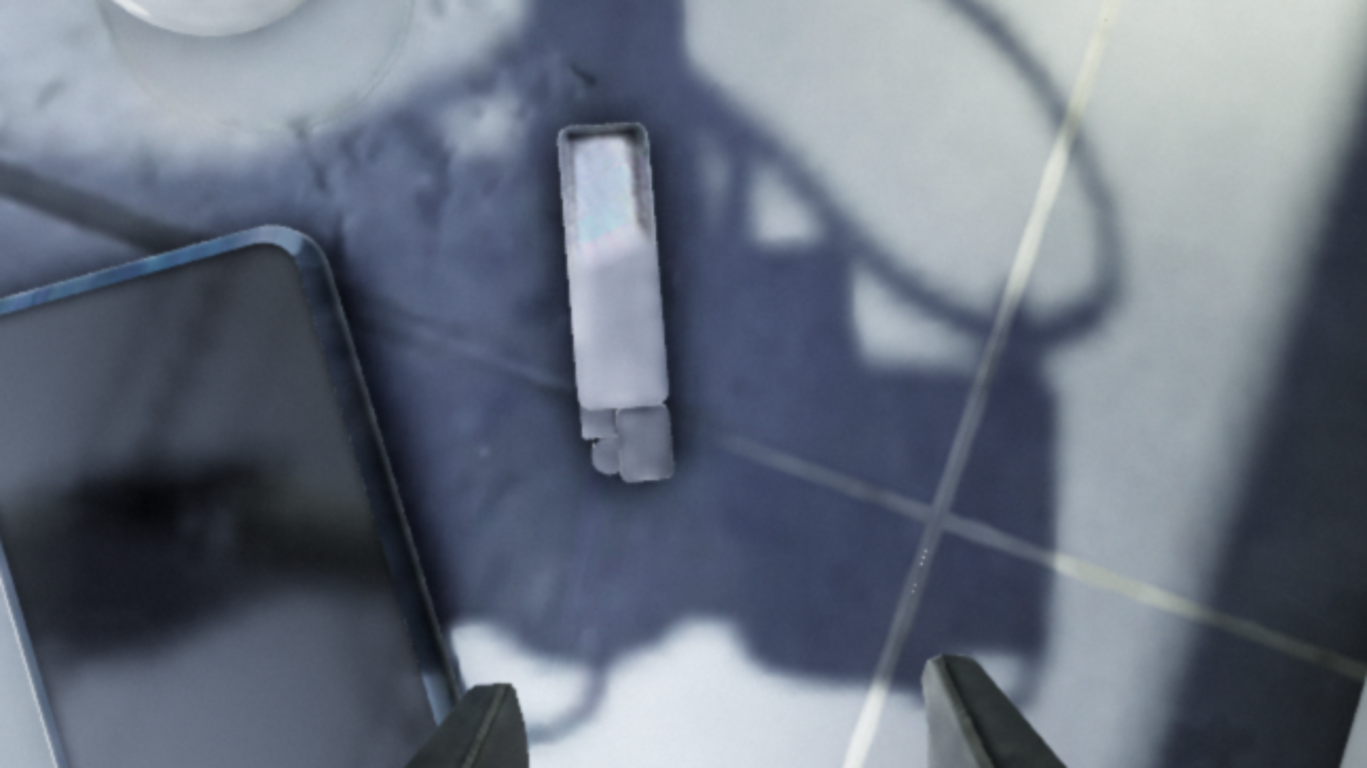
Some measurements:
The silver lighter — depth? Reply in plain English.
The range from the camera to the silver lighter is 17.5 cm.

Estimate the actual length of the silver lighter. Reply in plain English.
The longest measurement of the silver lighter is around 7.7 cm.

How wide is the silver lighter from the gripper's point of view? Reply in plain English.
In reality, the silver lighter is 1.9 cm wide.

